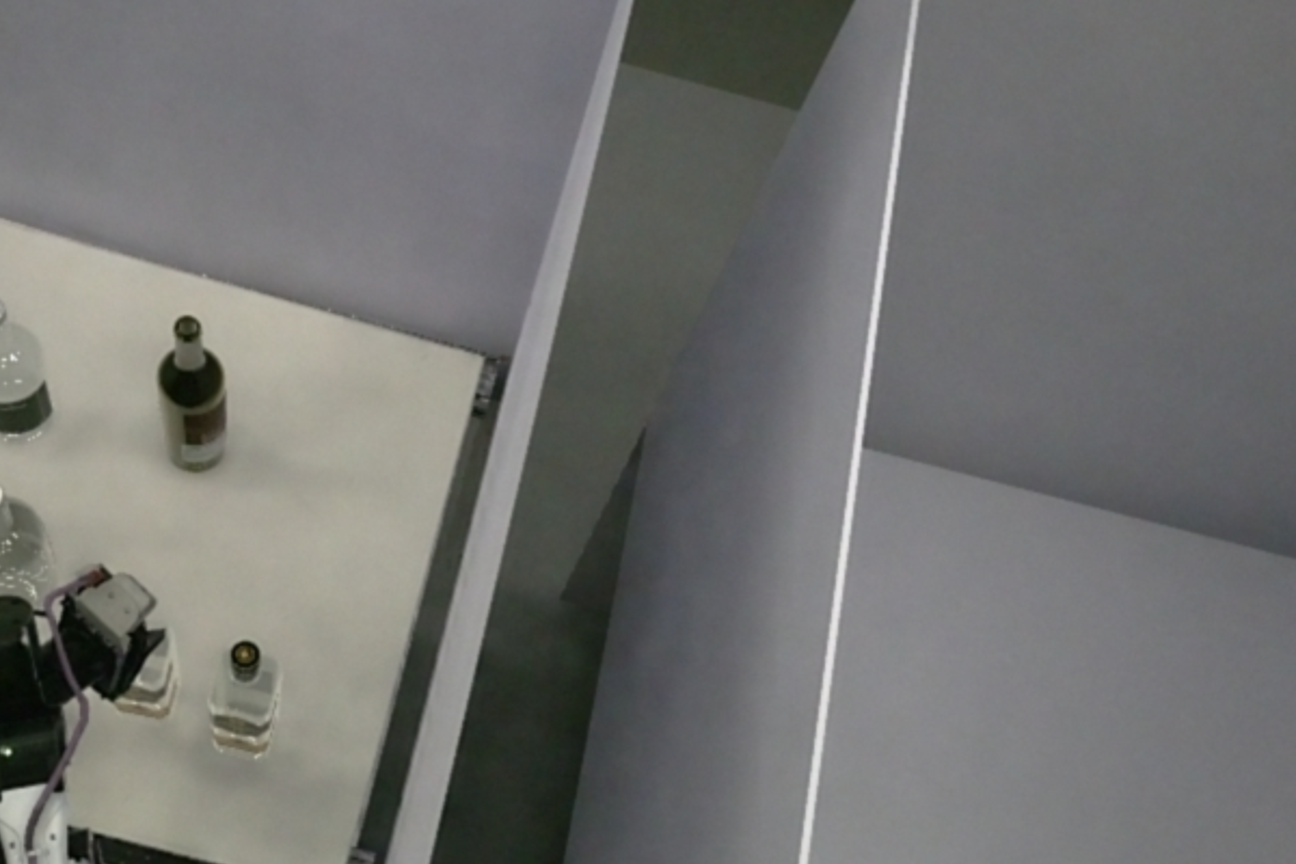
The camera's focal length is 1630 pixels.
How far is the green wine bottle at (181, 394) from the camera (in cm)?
174.8
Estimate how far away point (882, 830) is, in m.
1.934
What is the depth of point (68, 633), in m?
1.515
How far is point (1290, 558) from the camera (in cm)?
217.6
